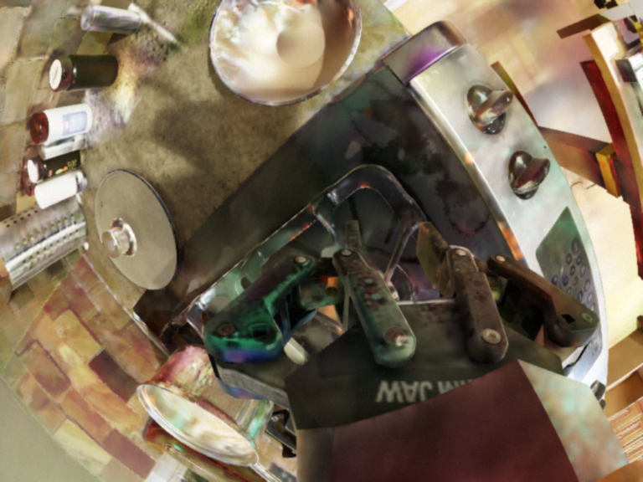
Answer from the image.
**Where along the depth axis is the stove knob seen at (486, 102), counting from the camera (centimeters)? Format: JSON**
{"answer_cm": 21.4}

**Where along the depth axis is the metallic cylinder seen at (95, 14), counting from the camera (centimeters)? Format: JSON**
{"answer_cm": 17.8}

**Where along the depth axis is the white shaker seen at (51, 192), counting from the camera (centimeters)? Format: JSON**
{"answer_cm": 30.2}

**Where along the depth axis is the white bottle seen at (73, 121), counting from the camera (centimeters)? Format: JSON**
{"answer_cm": 28.2}

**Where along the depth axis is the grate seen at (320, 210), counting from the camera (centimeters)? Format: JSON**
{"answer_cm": 23.7}

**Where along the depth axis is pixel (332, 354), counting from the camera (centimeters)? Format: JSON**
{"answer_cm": 7.6}

